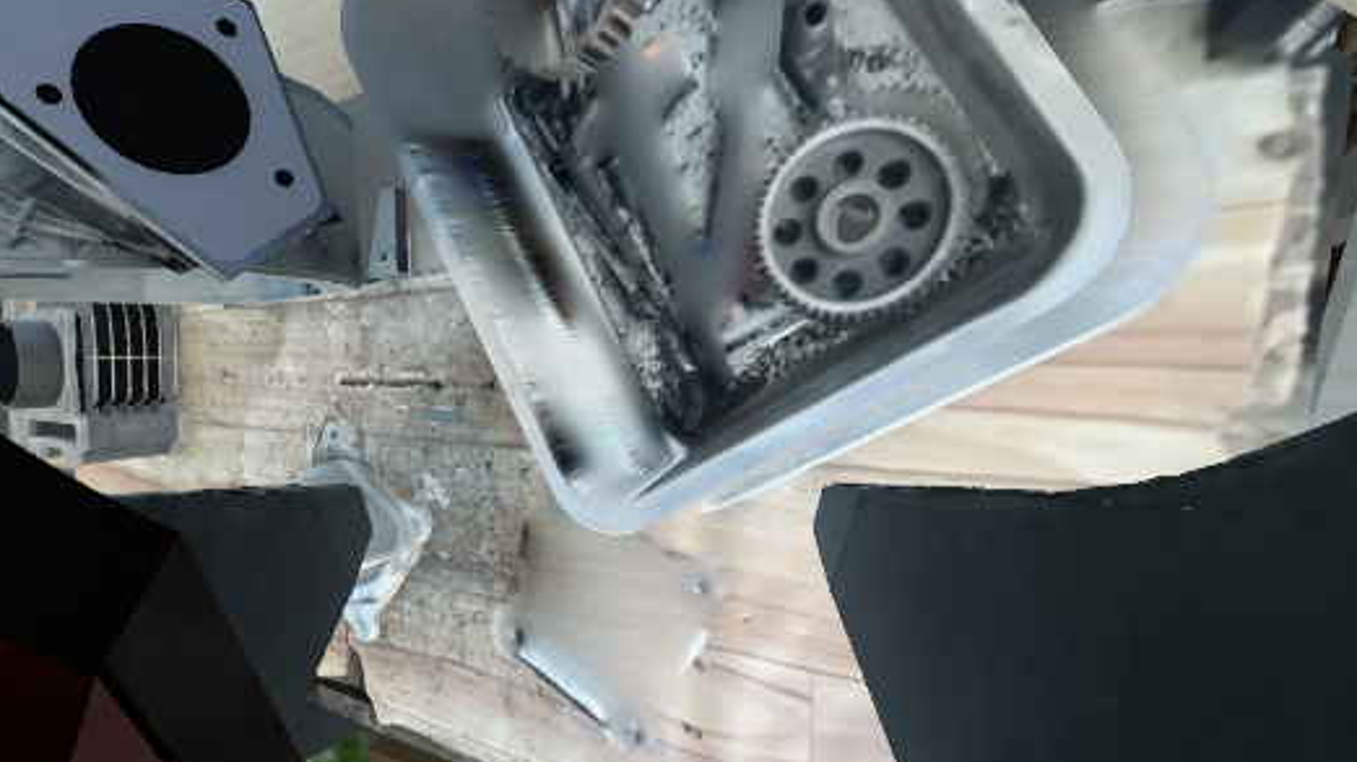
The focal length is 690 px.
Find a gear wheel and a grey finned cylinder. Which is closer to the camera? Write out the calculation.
Gear wheel: pixel (788, 232), depth ≈ 24.4 cm
Grey finned cylinder: pixel (87, 396), depth ≈ 45.8 cm
Depths: 24.4 < 45.8
Closer to the camera: gear wheel
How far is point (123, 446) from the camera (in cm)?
47.6
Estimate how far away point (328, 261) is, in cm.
33.8
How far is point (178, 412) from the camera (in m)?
0.50
